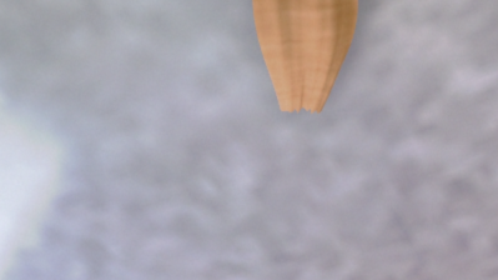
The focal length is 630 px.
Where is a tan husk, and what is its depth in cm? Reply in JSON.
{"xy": [320, 40], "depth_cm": 17.5}
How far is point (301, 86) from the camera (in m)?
0.191
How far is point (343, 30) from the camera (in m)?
0.176
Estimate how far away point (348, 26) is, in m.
0.176
